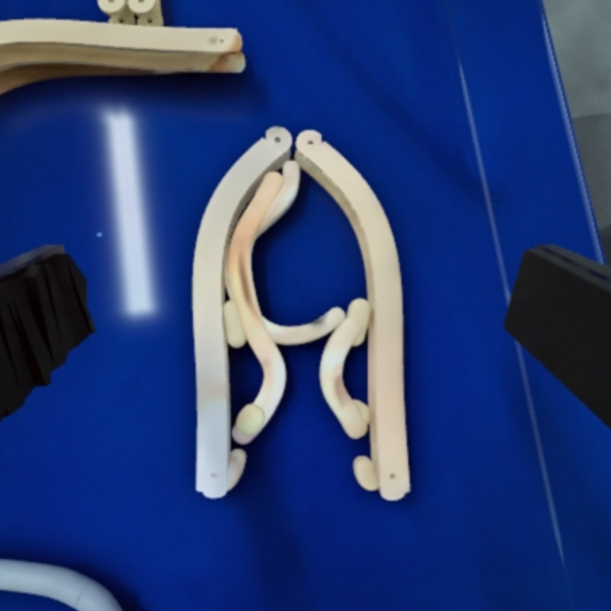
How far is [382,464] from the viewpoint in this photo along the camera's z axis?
120 mm

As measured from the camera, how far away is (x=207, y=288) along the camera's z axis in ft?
0.414

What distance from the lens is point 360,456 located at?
128 millimetres

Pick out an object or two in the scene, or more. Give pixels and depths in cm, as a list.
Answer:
- light grey cable (67, 586): 11.1 cm
- beige bar (74, 42): 12.8 cm

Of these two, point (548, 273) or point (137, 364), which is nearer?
point (548, 273)

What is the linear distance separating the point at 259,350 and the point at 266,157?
68 millimetres

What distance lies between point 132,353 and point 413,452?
0.105m

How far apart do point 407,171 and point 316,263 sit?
0.165ft

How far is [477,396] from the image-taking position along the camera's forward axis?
0.447ft

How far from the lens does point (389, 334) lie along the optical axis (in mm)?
127

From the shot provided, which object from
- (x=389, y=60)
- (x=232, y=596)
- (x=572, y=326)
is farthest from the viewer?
(x=389, y=60)

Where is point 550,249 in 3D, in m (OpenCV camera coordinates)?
(0.049, -0.011, 0.079)

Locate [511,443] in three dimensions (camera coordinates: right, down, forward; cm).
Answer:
(7.1, 4.8, 13.4)

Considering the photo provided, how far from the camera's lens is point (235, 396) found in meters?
0.133

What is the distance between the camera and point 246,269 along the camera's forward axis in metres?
0.127

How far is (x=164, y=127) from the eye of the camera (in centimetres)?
14.6

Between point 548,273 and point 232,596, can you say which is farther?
point 232,596

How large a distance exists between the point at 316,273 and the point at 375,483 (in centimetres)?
7.4
